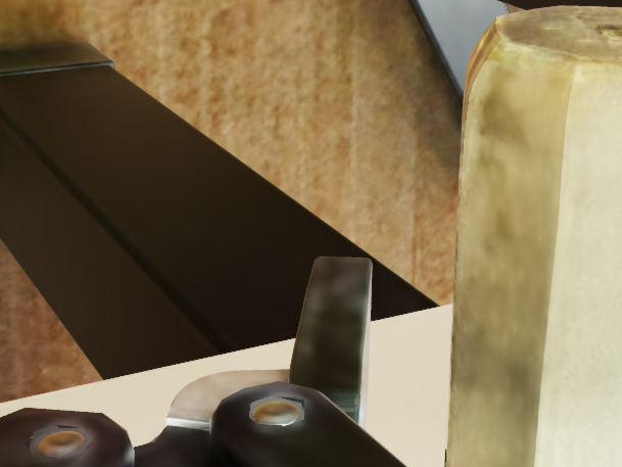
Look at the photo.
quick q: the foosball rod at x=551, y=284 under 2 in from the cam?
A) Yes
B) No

B

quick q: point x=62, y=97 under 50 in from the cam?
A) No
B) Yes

B

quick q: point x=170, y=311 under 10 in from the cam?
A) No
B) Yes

A

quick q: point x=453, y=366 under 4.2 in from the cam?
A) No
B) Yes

A

